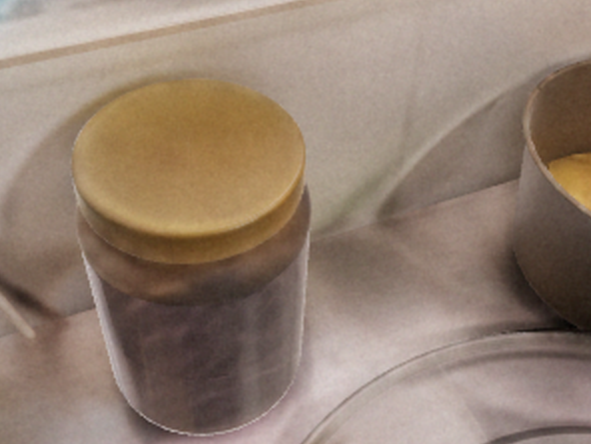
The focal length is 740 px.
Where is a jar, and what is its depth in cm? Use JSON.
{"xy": [232, 263], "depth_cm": 33.7}
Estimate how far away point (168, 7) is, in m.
0.385
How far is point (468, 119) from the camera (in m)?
0.520
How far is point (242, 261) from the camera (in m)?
0.339
